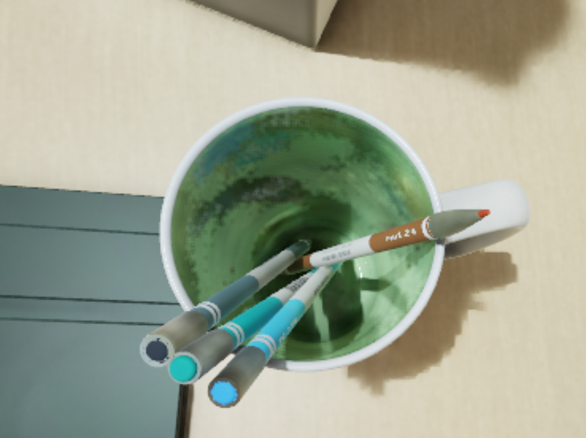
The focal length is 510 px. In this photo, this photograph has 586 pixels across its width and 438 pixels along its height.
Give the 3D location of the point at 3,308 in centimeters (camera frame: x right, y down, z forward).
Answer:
(-14.0, 4.8, 29.7)

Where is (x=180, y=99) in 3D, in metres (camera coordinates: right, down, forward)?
(-0.060, -0.068, 0.332)

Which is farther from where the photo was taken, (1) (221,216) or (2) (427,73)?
(2) (427,73)

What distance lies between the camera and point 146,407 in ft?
0.918

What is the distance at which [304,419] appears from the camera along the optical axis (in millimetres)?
284

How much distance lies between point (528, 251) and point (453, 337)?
0.073 metres

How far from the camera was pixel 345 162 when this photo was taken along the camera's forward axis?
0.675 feet

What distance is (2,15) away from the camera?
0.349 metres

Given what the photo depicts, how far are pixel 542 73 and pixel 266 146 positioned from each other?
0.229 m

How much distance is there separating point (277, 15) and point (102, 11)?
106 mm

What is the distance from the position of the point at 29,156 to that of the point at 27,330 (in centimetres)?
9.8

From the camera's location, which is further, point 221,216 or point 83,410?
point 83,410

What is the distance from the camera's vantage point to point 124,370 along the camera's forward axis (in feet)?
0.935

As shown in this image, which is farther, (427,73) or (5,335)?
(427,73)

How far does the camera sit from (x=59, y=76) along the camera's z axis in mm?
339

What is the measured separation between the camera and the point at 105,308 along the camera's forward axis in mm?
293

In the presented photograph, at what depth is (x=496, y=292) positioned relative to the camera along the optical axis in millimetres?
292
